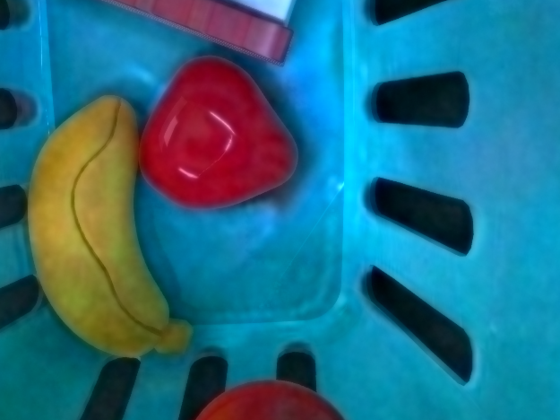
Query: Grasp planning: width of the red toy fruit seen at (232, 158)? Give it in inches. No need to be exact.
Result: about 2 in
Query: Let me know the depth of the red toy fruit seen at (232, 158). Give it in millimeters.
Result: about 221 mm
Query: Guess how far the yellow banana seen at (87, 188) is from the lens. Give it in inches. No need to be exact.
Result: about 8 in
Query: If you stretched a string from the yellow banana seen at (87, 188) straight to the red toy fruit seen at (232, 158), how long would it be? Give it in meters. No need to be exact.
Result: about 0.05 m
